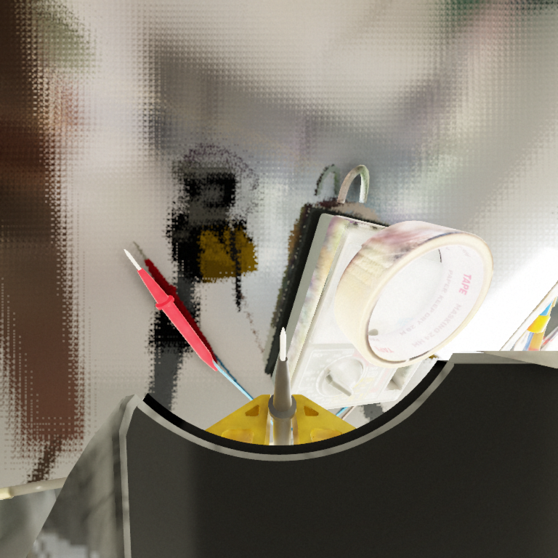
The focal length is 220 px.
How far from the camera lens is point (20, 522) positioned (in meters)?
0.408

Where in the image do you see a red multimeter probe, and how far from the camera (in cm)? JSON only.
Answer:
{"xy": [158, 296], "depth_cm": 13.2}

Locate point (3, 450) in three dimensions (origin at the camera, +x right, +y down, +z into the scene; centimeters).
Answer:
(-19.4, 12.1, 15.8)

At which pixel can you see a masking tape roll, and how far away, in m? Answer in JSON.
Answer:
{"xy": [390, 245], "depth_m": 0.114}

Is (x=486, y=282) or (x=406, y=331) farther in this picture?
(x=406, y=331)

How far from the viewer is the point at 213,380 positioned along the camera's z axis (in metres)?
0.187

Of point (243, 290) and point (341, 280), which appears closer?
point (341, 280)

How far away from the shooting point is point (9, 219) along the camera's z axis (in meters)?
0.106

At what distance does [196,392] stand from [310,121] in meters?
0.211

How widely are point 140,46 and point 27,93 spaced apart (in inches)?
1.94

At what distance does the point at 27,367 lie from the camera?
0.138 m

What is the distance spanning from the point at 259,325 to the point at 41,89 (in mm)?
164

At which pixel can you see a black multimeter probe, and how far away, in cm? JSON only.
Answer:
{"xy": [282, 419], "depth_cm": 8.0}

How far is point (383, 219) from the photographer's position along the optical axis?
0.164 metres

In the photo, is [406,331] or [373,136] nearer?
[373,136]

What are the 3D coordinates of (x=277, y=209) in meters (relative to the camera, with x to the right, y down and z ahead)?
(-0.001, -0.043, 0.140)

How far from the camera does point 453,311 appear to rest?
0.490 feet

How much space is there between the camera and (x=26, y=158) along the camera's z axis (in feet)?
0.324

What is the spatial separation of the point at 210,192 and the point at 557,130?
0.262 metres

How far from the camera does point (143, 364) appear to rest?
6.34 inches
